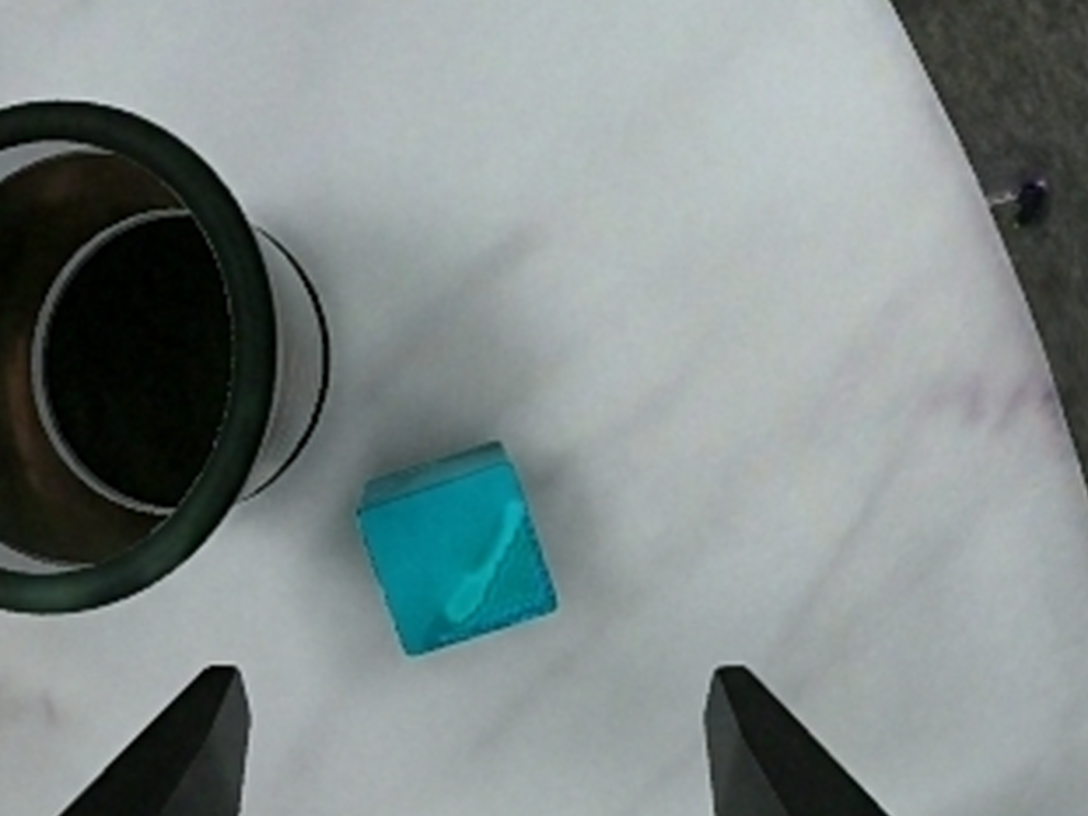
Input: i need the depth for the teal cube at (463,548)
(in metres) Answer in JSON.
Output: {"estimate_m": 0.206}
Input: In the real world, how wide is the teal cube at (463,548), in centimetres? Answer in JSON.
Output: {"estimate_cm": 3.8}
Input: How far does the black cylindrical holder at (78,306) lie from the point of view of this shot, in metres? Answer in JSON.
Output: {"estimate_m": 0.229}
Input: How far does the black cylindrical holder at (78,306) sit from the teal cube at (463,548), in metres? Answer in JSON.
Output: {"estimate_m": 0.128}
